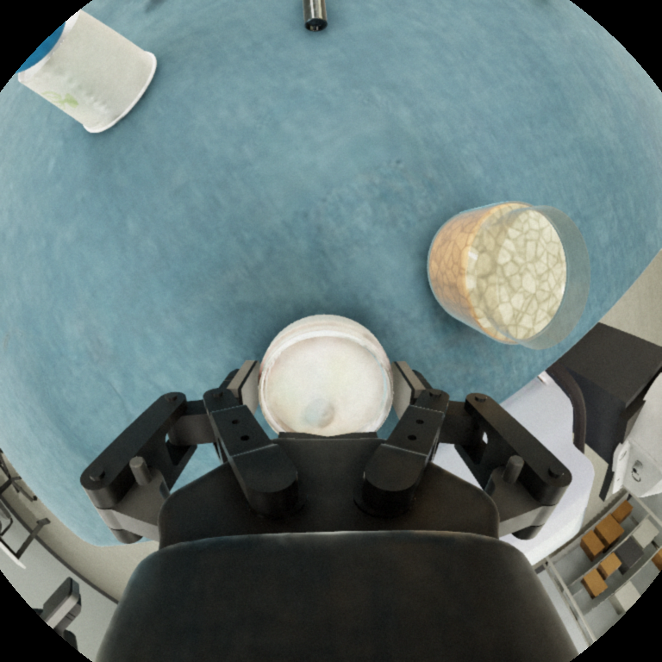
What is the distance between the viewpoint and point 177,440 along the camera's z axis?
0.310 ft

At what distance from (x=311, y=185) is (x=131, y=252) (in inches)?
4.84

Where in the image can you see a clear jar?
[526,281]

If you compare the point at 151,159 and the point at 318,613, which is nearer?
the point at 318,613

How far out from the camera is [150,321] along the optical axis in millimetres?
159

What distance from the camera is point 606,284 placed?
160 millimetres

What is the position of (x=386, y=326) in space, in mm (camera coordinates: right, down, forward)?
(33, -3, 165)

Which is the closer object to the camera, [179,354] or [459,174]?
[459,174]

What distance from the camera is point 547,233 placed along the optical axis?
100 millimetres

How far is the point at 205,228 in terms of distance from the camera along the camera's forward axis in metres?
0.146

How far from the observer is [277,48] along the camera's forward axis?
0.113 meters

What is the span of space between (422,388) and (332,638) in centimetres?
10.9

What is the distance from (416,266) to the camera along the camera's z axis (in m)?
0.155

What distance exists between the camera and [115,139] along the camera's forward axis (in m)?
0.123

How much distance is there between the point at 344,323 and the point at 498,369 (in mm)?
125

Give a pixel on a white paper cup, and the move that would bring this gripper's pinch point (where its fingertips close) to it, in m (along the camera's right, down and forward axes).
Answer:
(140,76), offset (-0.125, -0.195, -0.051)

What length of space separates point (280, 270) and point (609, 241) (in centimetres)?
27.5

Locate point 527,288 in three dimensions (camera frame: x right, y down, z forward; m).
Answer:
(0.091, -0.020, 0.107)

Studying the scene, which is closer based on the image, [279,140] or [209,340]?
[279,140]
